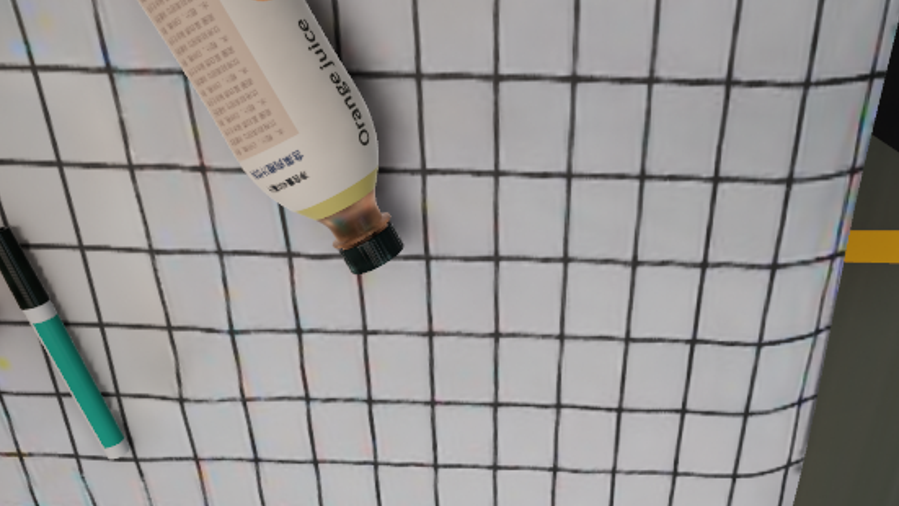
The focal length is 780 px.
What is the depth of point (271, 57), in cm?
32.3
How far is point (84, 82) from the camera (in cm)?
38.8
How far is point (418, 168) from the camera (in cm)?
40.3
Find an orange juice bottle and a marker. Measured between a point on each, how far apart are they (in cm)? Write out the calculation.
Orange juice bottle: at (265, 31), depth ≈ 32.0 cm
Marker: at (69, 368), depth ≈ 45.1 cm
Offset across the image ≈ 21.2 cm
Depth offset = 45.1 − 32.0 = 13.1 cm
Straight-line distance = √(offset across the image² + depth offset²) = √(21.2² + 13.1²) = 24.9 cm
